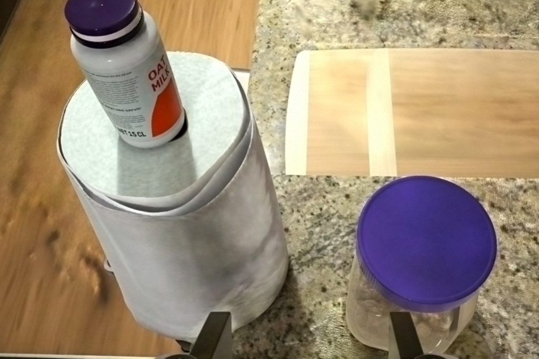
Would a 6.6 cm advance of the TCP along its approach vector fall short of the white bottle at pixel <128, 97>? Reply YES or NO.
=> YES
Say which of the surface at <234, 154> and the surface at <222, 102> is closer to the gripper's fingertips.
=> the surface at <234, 154>
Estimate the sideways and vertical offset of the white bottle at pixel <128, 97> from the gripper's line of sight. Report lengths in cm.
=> 10.7 cm left / 8.5 cm up
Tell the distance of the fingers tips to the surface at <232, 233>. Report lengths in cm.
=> 21.2 cm
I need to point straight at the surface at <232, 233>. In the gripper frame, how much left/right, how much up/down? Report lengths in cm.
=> 5.9 cm left / 1.4 cm down
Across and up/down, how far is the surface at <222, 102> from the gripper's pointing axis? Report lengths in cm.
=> 6.5 cm left / 8.1 cm up
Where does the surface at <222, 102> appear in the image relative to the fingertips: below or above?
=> above
